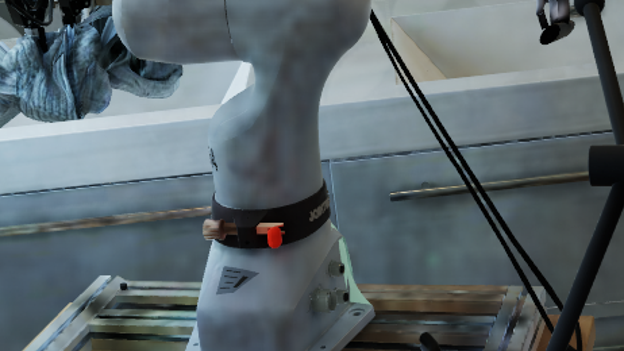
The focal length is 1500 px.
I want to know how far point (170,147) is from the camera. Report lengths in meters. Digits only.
1.87
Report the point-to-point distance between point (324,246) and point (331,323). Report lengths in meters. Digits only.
0.08
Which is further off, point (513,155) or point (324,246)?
point (513,155)
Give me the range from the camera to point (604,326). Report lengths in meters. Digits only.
1.94
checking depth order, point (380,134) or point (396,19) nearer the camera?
point (380,134)
